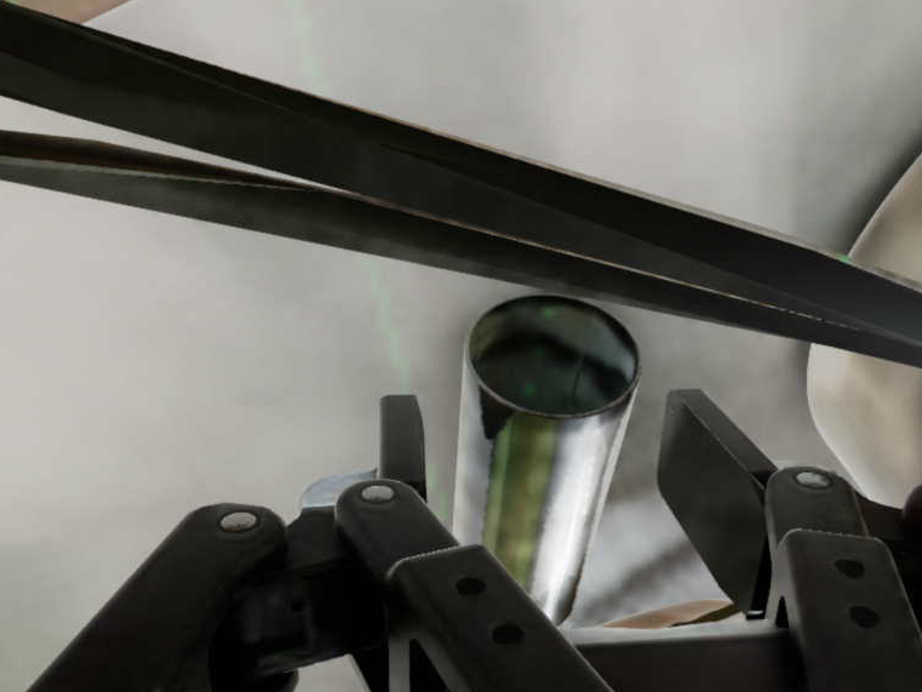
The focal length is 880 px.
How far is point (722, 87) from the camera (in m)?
0.149
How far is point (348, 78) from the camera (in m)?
0.124
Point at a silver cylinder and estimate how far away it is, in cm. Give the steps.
Pixel: (539, 360)
Endpoints: (459, 430), (612, 474)
Apparent span = √((612 − 459)² + (474 − 430)²) = 159 px
True span ≈ 3.1 cm
Depth = focal length × true span / apparent span = 880 × 3.1 / 159 = 17.2 cm
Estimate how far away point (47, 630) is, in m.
0.196
